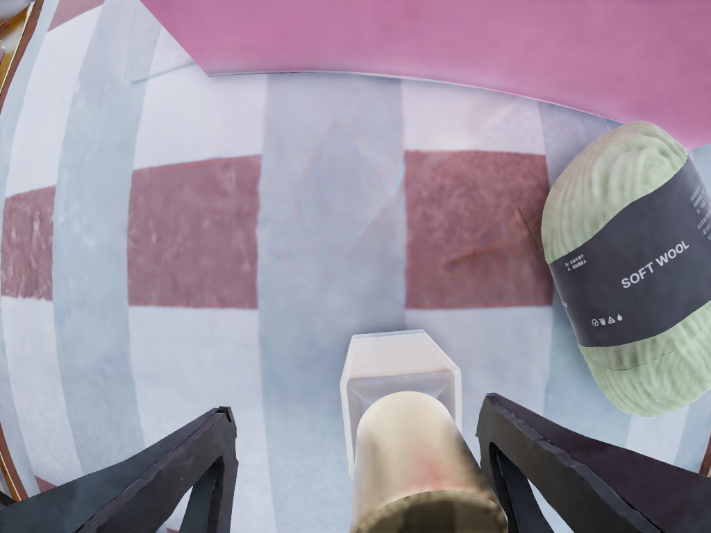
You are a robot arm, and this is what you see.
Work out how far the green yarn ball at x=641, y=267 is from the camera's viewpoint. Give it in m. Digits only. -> 0.082
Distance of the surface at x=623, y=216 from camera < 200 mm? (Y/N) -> Y
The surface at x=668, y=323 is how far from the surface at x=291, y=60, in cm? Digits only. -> 17.9
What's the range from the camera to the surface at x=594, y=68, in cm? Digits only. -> 10.3
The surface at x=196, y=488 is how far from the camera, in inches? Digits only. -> 2.8
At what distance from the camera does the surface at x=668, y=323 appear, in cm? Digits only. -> 8.0
